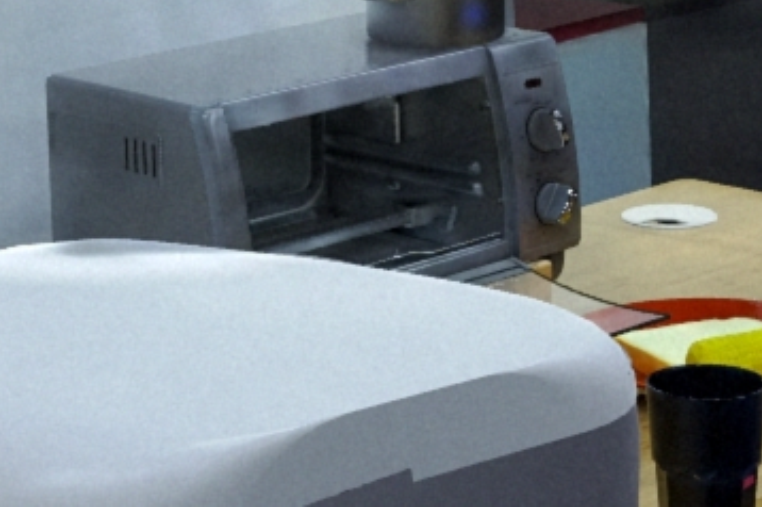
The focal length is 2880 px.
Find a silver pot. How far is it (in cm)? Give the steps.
Pixel: (452, 22)
Endpoints: (366, 11), (504, 9)
Span in the image = √((504 - 366)² + (11 - 9)²) = 138 px
Actual span ≈ 11.3 cm
Distance from the camera = focal length × actual span / span in the image = 2880 × 11.3 / 138 = 235.8 cm
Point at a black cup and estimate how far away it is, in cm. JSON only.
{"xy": [694, 444], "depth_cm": 179.8}
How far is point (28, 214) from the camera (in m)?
2.40
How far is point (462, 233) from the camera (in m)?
2.39
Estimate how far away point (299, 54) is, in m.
2.33
